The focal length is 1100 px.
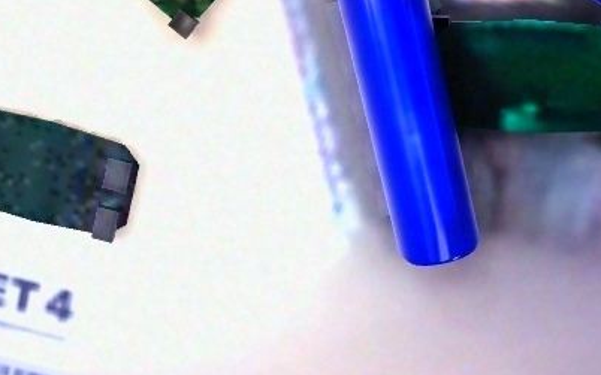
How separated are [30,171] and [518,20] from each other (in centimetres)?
11.6

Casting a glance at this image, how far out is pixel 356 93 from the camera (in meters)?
0.251

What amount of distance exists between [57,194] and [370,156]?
7.4cm

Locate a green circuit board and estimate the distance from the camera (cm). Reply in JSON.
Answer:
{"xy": [9, 172], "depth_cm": 26.0}

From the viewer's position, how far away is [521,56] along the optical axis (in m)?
0.236

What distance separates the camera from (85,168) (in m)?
0.259

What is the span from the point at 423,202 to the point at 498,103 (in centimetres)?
2.8

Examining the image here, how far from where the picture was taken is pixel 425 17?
0.230 m

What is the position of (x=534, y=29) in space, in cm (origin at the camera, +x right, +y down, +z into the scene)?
(5.0, -3.4, 23.4)

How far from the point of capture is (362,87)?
238 millimetres

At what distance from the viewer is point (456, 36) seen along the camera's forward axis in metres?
0.239

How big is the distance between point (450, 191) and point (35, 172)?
97 mm

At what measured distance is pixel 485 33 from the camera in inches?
9.32

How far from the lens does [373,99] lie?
0.769 feet

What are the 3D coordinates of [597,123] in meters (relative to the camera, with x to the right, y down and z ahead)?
(0.064, -0.014, 0.236)
